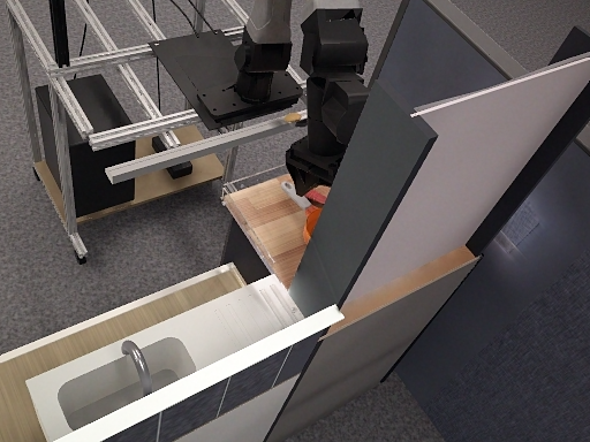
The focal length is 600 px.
Is the wood-grain panel at (80, 326) nearer to the point the photo was taken from than point (36, 337)? Reply YES or NO.
YES
Camera-to-point (375, 275) range, in cm? Just the number.
89.3
Point (255, 221) is how far from the wood-grain panel at (80, 326), in cm? Just the number.
31.5
Which of point (527, 104) and point (36, 329) is at the front, depth-wise?
point (527, 104)
Find the distance between point (255, 221) and the camera. In cm, please. Just the number.
97.7
Work out how far point (125, 52) is from the camera's viewpoint. In cm, please. Just the number.
116.4
Along the viewing direction, how far away is point (176, 15), in cm? Just the number.
224.6
Determine the distance from point (375, 275) to point (125, 52). In cm, please. Just the number.
66.1
